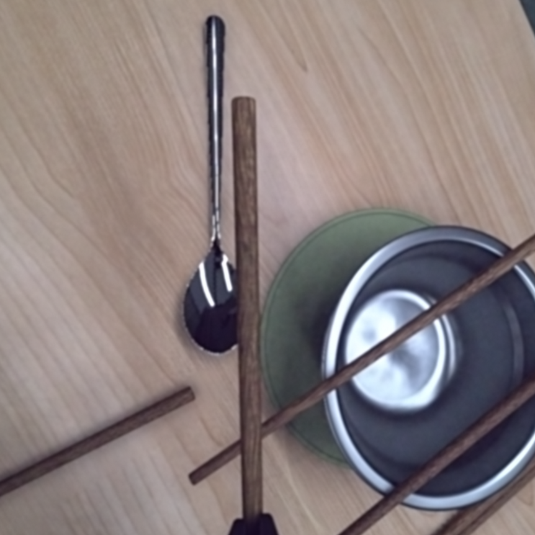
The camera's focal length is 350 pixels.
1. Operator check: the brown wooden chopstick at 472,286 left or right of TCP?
right
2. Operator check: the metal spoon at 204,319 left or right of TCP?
left
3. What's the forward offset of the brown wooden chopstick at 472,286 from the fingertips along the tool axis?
7.9 centimetres
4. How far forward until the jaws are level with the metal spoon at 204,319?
9.4 centimetres
